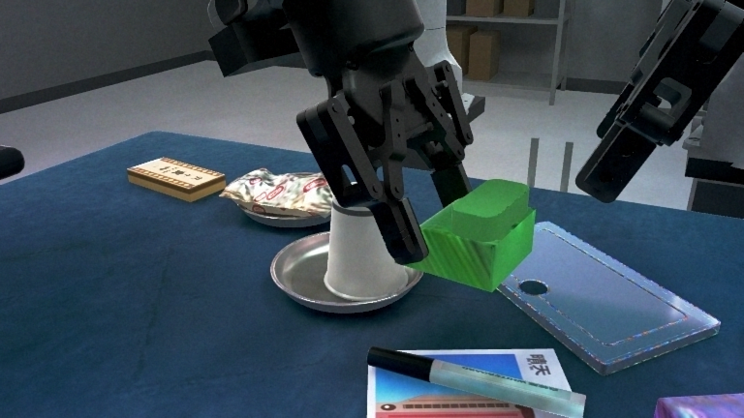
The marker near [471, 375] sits 15.7 inches from the camera.
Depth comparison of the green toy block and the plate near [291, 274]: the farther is the plate.
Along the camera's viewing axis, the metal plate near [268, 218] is 24.8 inches out.
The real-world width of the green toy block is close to 2.6 inches.
